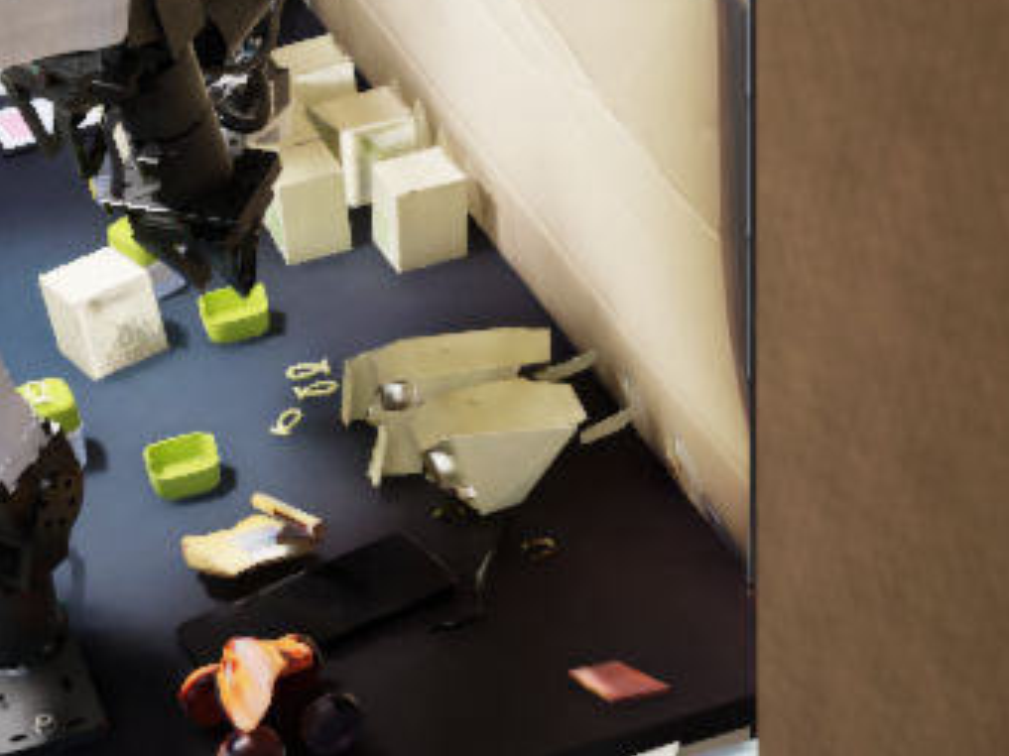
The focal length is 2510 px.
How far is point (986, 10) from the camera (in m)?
0.82
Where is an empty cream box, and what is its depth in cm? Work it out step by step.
Position in the image: (462, 427)
Opposite edges: (369, 471), (577, 430)
Size in the image = √((577 - 369)² + (471 - 430)²) = 212 px
Physical size ≈ 13.7 cm
Depth = focal length × physical size / size in the image = 2510 × 13.7 / 212 = 162.2 cm
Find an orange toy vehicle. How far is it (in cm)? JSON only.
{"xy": [269, 680], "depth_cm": 139.4}
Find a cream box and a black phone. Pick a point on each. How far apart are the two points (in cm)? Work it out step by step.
Cream box: pixel (436, 224), depth ≈ 180.7 cm
Black phone: pixel (331, 614), depth ≈ 151.4 cm
Offset in the image plane ≈ 28.2 cm
Depth offset = 180.7 - 151.4 = 29.3 cm
Total distance = √(offset in the image plane² + depth offset²) = √(28.2² + 29.3²) = 40.7 cm
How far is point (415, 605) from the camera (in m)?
1.51
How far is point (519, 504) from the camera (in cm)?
159.0
